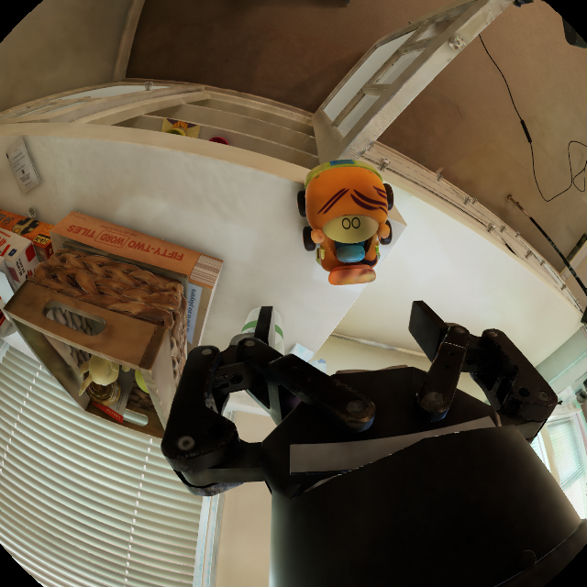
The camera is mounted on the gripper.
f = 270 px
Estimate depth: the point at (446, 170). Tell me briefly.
45.7 inches.

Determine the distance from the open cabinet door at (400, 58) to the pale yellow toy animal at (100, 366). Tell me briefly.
30.6 inches or so.

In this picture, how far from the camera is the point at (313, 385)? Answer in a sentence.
It's 3.2 inches away.

